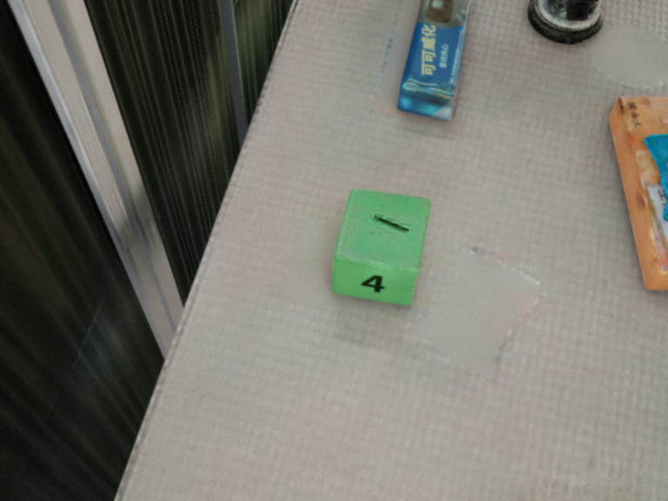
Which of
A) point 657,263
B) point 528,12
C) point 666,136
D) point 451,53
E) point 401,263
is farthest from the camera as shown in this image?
point 528,12

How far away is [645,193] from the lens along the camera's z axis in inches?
29.71

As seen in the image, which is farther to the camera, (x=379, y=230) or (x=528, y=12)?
(x=528, y=12)

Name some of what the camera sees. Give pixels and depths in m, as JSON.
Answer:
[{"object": "green number cube", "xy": [368, 230], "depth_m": 0.687}, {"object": "blue cookie package", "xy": [439, 50], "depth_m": 0.829}]

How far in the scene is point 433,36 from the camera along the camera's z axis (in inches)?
33.02

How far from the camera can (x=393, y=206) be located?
2.295ft

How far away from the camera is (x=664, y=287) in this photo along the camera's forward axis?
738mm

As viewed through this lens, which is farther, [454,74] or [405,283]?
[454,74]

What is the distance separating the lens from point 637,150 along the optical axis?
0.78 metres

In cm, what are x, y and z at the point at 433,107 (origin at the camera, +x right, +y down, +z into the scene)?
(10.2, -14.6, 82.2)

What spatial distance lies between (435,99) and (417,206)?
0.533 ft

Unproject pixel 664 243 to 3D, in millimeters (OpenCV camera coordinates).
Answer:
(299, -7, 728)

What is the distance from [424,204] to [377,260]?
71mm

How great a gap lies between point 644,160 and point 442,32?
242 millimetres

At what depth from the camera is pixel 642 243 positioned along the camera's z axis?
0.75 metres

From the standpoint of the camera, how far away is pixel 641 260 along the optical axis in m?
0.75

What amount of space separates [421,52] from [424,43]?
13 millimetres

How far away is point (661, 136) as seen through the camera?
778 mm
